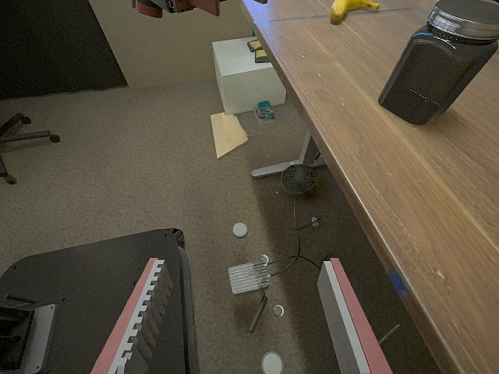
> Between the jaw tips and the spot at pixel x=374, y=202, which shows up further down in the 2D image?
the jaw tips
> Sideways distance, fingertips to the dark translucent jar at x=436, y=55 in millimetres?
right: 234 mm
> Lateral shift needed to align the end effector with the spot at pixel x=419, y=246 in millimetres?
right: 179 mm
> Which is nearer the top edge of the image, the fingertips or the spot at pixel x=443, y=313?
the fingertips
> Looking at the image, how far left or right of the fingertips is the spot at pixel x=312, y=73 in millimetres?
right: 123 mm
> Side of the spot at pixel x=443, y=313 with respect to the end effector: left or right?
right
